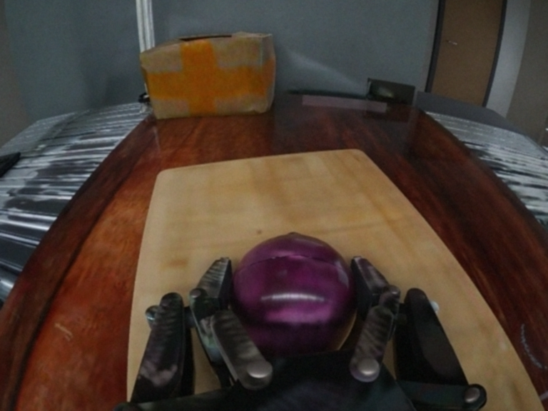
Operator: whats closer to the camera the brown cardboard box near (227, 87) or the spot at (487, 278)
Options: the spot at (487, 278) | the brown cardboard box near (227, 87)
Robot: the spot at (487, 278)
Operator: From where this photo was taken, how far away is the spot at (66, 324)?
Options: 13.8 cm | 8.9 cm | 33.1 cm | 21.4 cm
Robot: 13.8 cm
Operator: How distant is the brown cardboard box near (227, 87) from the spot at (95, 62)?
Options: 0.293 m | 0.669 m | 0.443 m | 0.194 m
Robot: 0.443 m
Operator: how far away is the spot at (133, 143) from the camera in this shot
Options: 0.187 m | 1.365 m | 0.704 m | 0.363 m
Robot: 0.363 m
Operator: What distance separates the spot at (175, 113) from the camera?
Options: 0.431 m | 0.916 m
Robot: 0.431 m
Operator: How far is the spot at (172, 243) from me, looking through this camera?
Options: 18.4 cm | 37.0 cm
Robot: 18.4 cm
